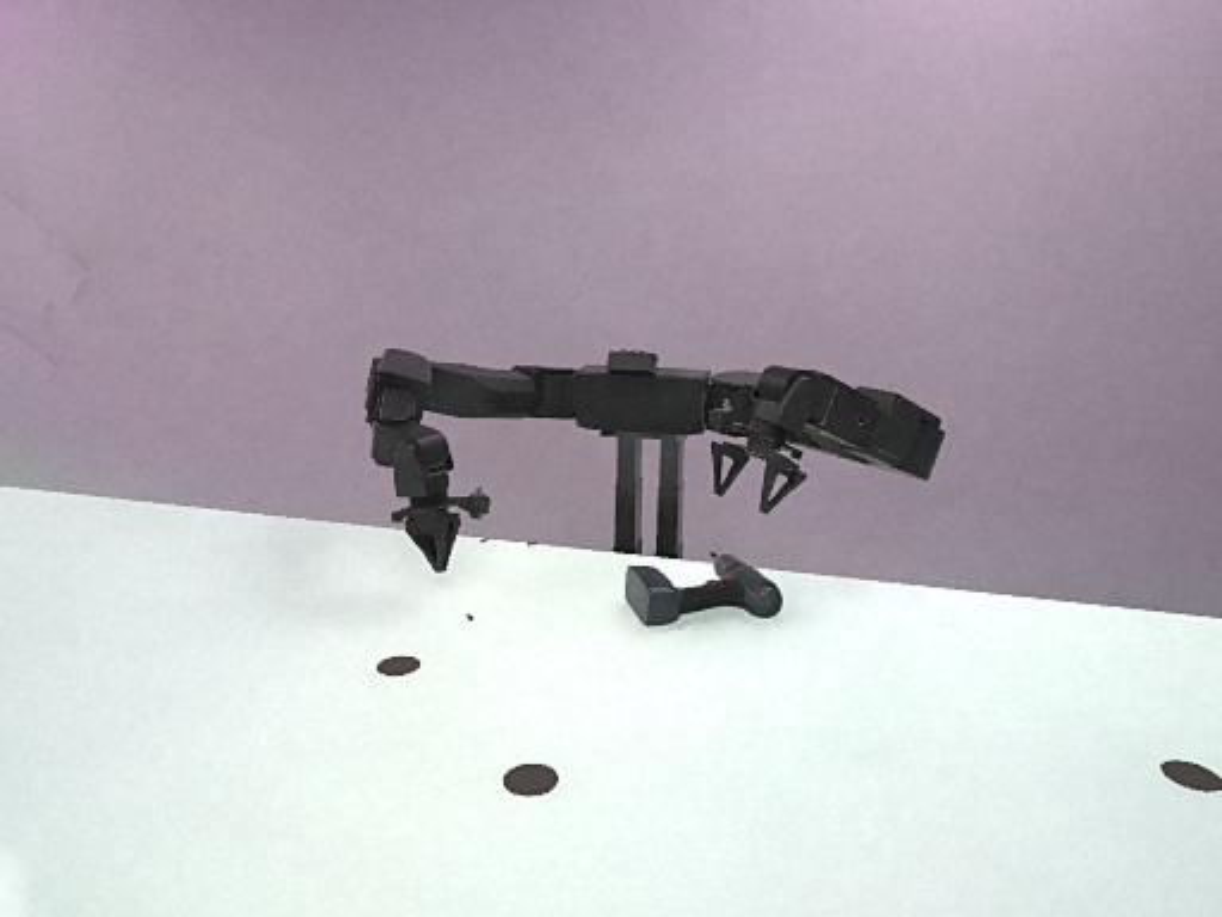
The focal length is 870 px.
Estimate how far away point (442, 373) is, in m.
1.59
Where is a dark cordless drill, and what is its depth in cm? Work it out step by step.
Pixel: (762, 598)
Endpoints: (625, 594), (772, 582)
Span in pixels = sqrt((772 - 625)^2 + (594 - 582)^2) = 147 px
Physical span: about 21.2 cm
Distance = focal length * physical span / span in pixels = 870 * 21.2 / 147 = 125.5 cm
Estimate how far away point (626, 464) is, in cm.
187.8
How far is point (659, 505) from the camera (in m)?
1.88
